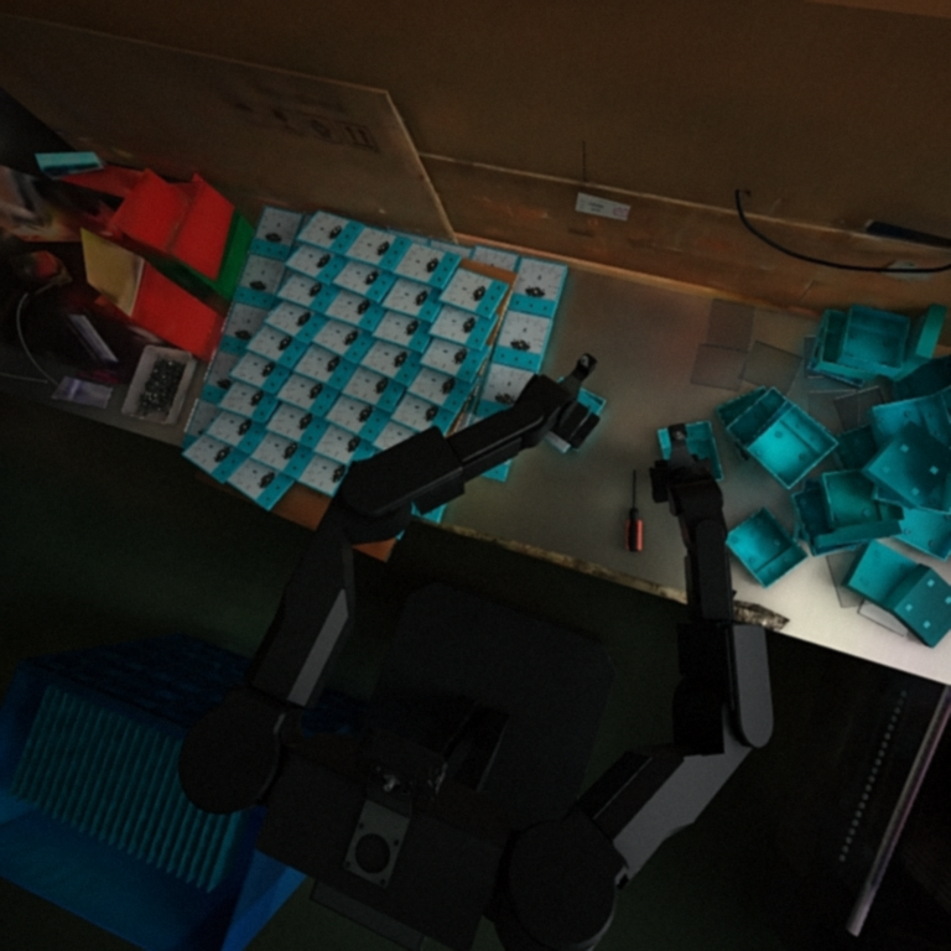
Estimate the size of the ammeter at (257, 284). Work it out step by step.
Physical size ≈ 11.3 cm
Endpoints: (251, 304), (266, 255)
Size in the image = √((266 - 251)² + (304 - 255)²) = 51 px
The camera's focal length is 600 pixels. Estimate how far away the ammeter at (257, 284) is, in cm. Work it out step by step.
Distance from the camera = focal length × physical size / size in the image = 600 × 11.3 / 51 = 132.9 cm
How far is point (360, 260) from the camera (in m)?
1.23
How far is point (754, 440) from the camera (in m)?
1.07
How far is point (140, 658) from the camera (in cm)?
169.9
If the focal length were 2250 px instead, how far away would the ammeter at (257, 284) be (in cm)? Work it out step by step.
Distance from the camera = focal length × physical size / size in the image = 2250 × 11.3 / 51 = 498.5 cm
